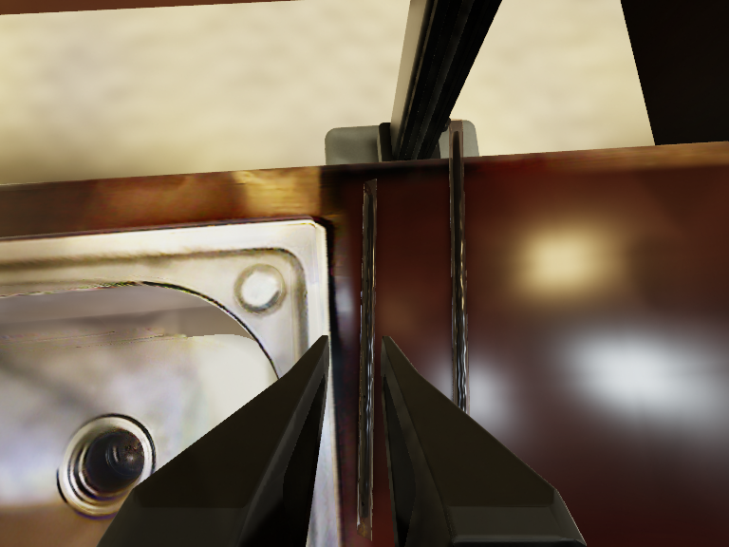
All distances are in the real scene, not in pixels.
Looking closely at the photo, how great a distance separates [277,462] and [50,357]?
0.482 metres

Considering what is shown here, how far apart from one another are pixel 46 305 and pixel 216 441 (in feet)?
1.015

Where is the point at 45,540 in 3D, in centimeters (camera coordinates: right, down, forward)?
(-36.5, 30.6, 32.3)

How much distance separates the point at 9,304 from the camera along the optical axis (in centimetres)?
22.4

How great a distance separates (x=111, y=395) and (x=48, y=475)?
0.109 meters

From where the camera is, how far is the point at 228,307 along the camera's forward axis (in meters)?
0.190

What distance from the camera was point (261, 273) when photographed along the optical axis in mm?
190

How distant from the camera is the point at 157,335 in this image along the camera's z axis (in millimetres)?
355

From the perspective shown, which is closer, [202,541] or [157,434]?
[202,541]

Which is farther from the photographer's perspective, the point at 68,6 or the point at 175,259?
the point at 68,6

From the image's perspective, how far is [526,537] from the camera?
38 millimetres

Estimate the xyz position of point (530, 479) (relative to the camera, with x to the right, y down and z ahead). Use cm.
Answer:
(2.7, 3.3, 4.6)

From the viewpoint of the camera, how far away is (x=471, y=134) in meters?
0.853

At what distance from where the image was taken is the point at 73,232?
0.621ft

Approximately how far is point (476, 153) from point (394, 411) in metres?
0.913

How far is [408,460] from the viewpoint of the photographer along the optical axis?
8.9cm

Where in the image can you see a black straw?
(367,251)

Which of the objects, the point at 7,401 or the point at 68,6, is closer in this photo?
the point at 7,401
